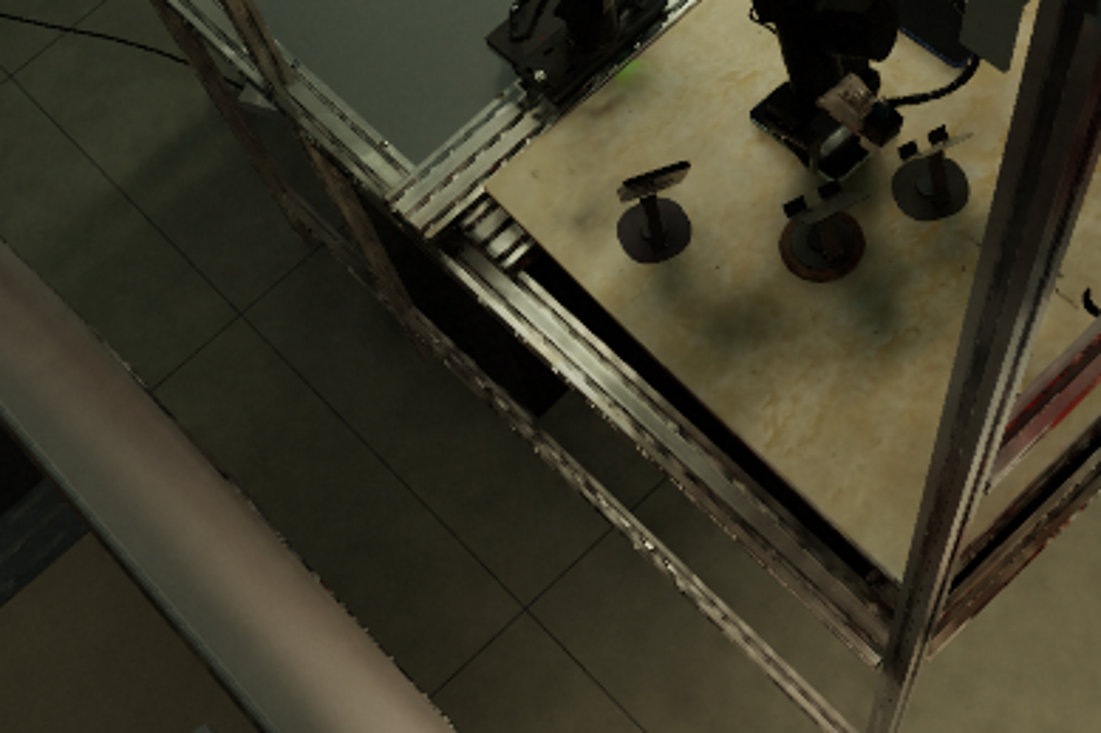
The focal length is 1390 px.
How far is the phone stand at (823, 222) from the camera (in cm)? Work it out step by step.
Actual size ≈ 10.6 cm
Edges: (820, 282), (825, 184)
Size in the image = √((825 - 820)² + (282 - 184)²) = 98 px
Depth = focal length · actual size / size in the image = 1390 · 10.6 / 98 = 150.3 cm
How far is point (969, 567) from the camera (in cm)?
149.6
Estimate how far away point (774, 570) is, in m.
1.500
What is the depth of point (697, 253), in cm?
158.2
